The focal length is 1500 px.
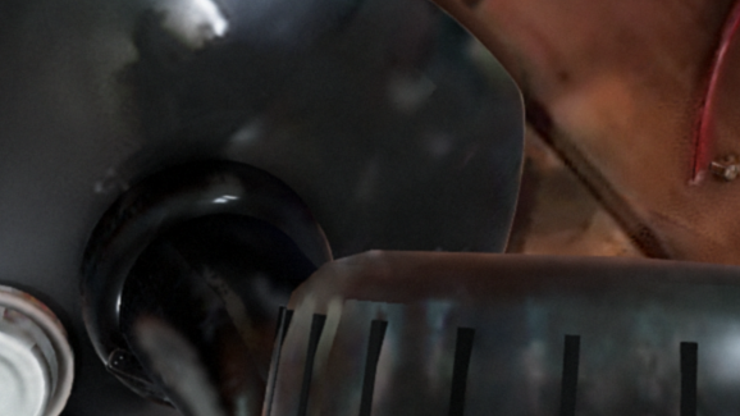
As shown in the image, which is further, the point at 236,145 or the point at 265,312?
the point at 236,145

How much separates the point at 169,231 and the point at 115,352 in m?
0.036

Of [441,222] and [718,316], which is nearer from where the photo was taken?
[718,316]

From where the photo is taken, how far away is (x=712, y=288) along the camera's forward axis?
0.159 m

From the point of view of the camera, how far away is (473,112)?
46.9 centimetres

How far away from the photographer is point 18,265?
42.9cm

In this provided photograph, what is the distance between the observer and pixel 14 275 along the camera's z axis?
0.429 meters

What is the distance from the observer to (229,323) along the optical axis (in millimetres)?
351

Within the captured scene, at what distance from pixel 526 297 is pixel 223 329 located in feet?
0.650

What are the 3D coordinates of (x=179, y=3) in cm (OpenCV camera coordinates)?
(-5.4, -5.8, 42.6)

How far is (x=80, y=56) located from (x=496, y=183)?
140 millimetres

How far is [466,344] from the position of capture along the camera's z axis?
0.160m

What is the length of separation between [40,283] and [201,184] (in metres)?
0.056

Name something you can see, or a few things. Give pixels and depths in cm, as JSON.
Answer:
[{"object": "grey cap", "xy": [18, 361], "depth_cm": 41.9}, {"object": "red wire", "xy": [723, 44], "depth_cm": 51.1}]

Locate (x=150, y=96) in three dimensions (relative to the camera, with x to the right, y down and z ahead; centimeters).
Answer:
(-6.2, -3.1, 42.5)

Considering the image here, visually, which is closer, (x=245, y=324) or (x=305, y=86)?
(x=245, y=324)

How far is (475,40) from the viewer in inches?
18.65

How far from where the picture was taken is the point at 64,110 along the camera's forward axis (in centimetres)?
42.2
